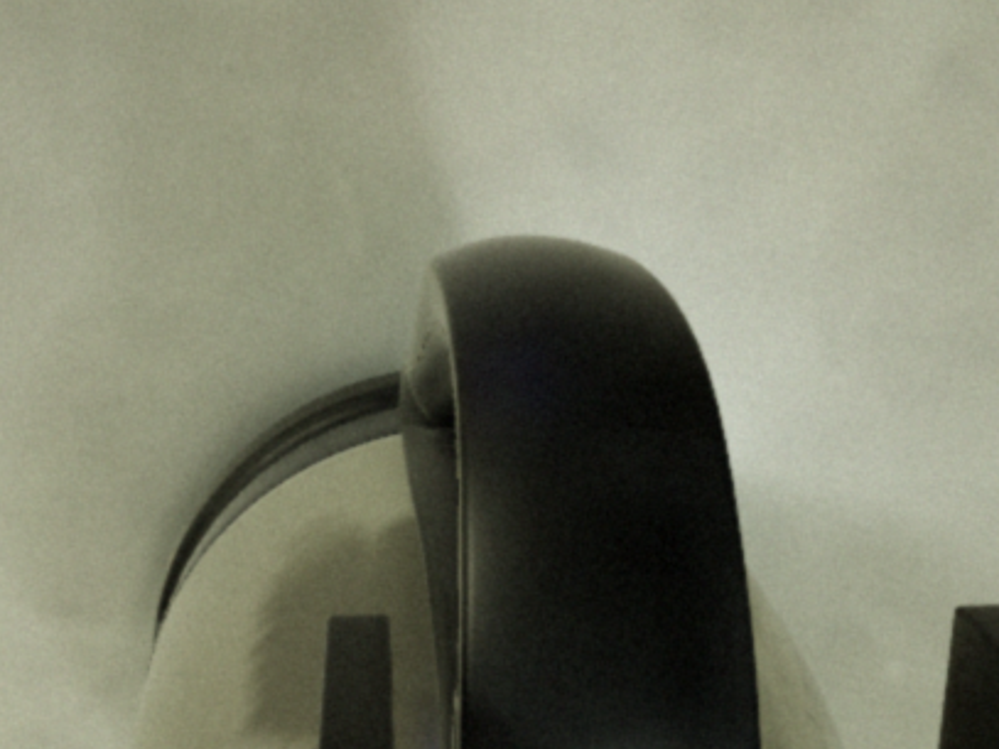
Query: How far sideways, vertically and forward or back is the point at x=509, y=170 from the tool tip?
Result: left 0.3 cm; up 3.7 cm; forward 20.5 cm
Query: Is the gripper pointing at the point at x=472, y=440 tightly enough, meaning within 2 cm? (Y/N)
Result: N
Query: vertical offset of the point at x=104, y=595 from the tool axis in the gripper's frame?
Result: down 7.5 cm
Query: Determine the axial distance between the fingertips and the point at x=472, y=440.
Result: about 0.7 cm
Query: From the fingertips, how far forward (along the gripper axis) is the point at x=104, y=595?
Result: about 20.4 cm
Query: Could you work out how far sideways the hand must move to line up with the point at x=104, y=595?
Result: left 11.1 cm
